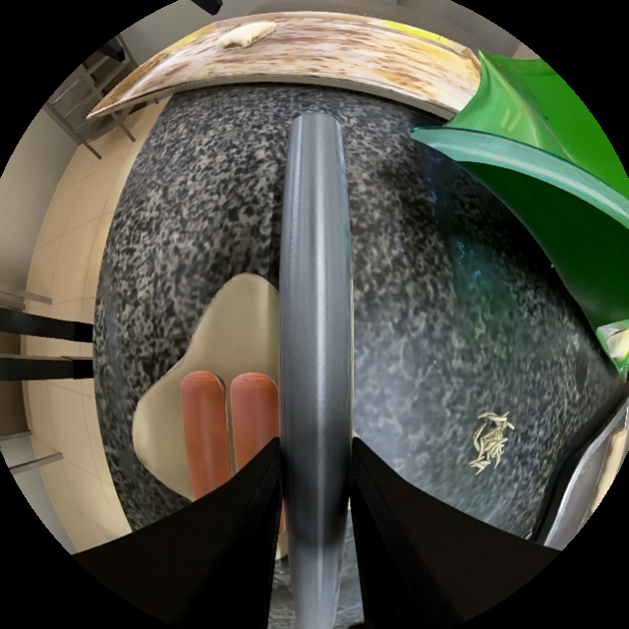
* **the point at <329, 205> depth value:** 3 in.
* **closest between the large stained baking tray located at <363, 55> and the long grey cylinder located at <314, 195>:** The long grey cylinder.
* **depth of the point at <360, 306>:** 5 in.
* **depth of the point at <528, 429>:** 4 in.
